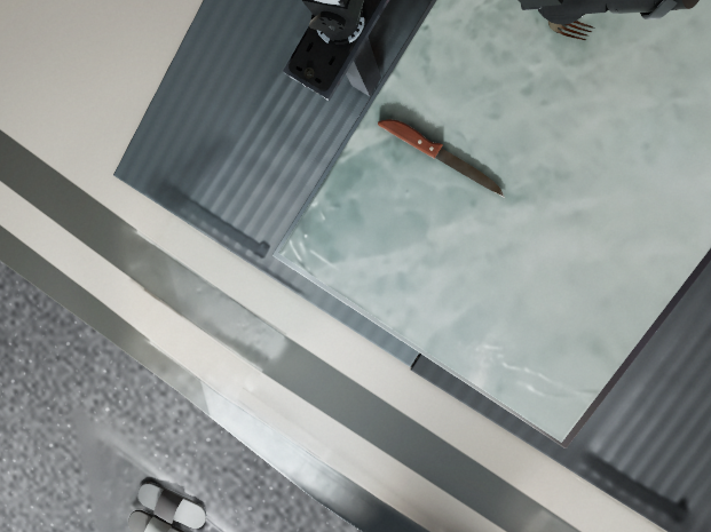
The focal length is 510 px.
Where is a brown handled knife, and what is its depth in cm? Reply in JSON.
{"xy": [415, 139], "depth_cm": 74.9}
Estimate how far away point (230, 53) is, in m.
1.127
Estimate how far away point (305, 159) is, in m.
1.110
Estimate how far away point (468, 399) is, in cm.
108.1
